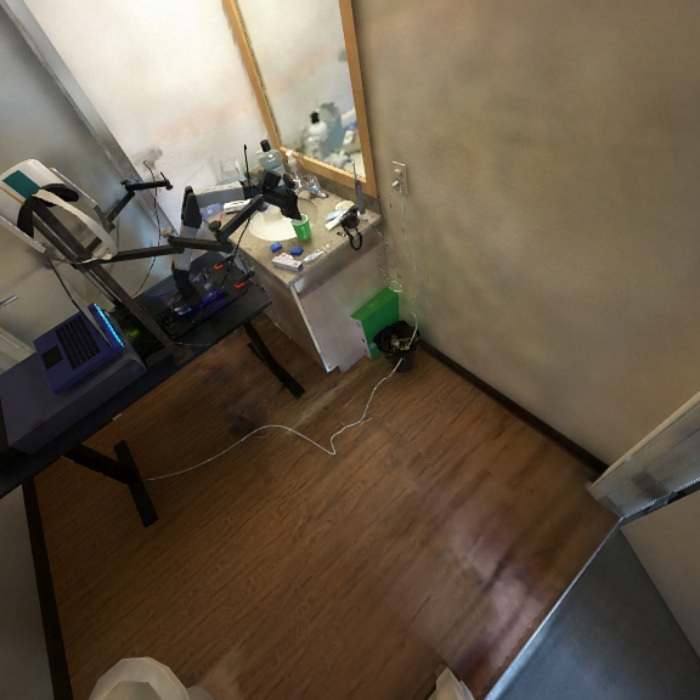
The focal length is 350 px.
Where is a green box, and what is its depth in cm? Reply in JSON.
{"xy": [387, 301], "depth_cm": 188.1}
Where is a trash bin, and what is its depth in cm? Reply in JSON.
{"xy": [404, 340], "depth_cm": 192.4}
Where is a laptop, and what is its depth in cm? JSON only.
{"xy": [57, 353], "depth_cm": 138.2}
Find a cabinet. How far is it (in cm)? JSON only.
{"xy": [320, 355], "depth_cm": 192.9}
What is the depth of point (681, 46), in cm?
62.6
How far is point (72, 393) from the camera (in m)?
1.309
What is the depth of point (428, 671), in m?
1.299
